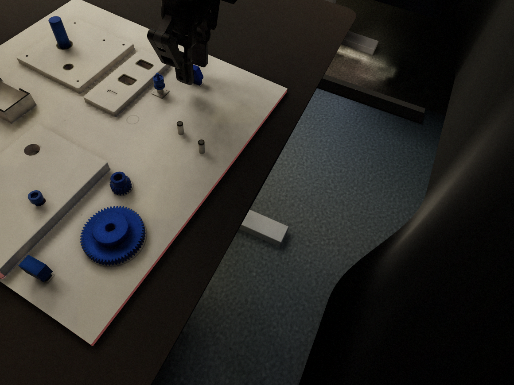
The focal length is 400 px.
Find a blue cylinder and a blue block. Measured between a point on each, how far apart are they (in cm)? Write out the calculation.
Blue cylinder: pixel (60, 36), depth ≈ 54.4 cm
Blue block: pixel (35, 265), depth ≈ 36.2 cm
Difference in the image plane ≈ 27.6 cm
Depth difference = 54.4 - 36.2 = 18.2 cm
Straight-line distance = √(difference in the image plane² + depth difference²) = √(27.6² + 18.2²) = 33.1 cm
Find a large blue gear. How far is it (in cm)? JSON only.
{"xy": [105, 236], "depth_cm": 39.0}
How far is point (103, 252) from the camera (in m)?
0.390
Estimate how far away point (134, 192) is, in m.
0.443
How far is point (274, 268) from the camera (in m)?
1.297
